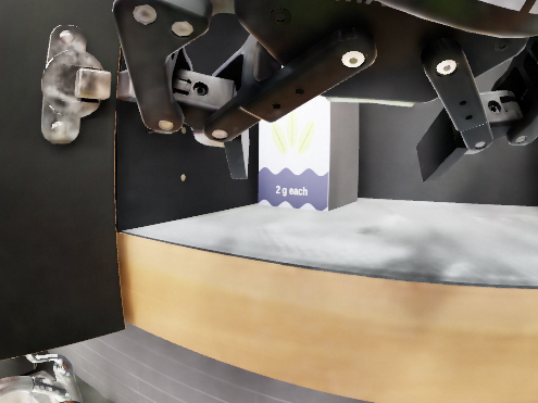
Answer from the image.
- Vertical misalignment, gripper frame, to point <352, 109>: how much and which way? Report lengths in metres. Return JSON. Positive means down.
- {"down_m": -0.121}
- Vertical misalignment, gripper frame, to point <177, 145>: how much and which way? Report lengths in metres. Return JSON. Positive means down.
- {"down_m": -0.037}
- Vertical misalignment, gripper frame, to point <211, 345>: how much and which way? Report lengths in metres. Return JSON. Positive means down.
- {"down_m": 0.087}
- How far must the arm move sideways so the gripper is aligned with point <211, 345>? Report lengths in metres. Return JSON. Count right as positive.
- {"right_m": -0.062}
